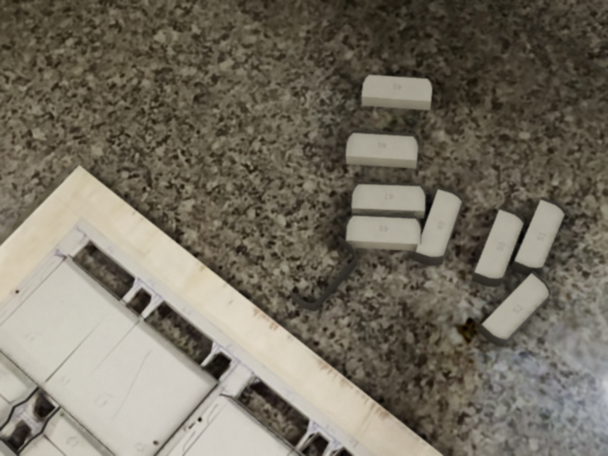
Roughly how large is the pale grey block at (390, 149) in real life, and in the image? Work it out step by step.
Actual size ≈ 6.9 cm
Edges: (345, 146), (418, 151)
Size in the image = √((418 − 345)² + (151 − 146)²) = 73 px
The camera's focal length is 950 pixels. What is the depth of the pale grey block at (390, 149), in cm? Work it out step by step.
Distance from the camera = focal length × actual size / size in the image = 950 × 6.9 / 73 = 89.8 cm
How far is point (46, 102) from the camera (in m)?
0.96
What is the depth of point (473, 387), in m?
0.82
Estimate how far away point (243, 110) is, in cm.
94.3
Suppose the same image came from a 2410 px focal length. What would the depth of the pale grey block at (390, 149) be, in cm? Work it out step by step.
Distance from the camera = focal length × actual size / size in the image = 2410 × 6.9 / 73 = 227.8 cm
